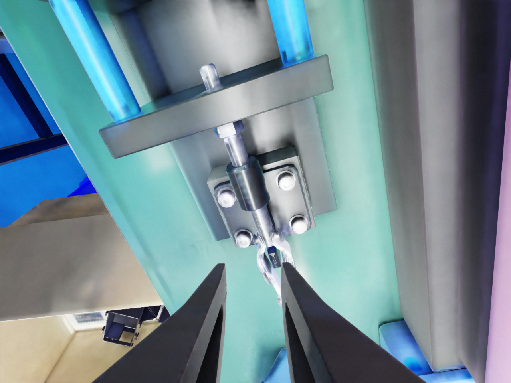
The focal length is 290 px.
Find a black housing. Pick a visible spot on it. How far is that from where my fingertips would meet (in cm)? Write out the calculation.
Where the fingertips would meet: pixel (253, 274), depth ≈ 11.4 cm
Black housing: pixel (115, 321), depth ≈ 82.9 cm
Ahead = object depth - fingertip depth = 82.9 - 11.4 = 71.5 cm
Right of the fingertips ≈ -40.3 cm
Down from the fingertips ≈ 34.4 cm
Total distance = √(ahead² + right² + down²) = √(71.5² + (-40.3)² + 34.4²) = 89.0 cm
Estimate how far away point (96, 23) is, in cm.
11.6
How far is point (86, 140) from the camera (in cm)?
21.8
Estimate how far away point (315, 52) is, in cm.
19.0
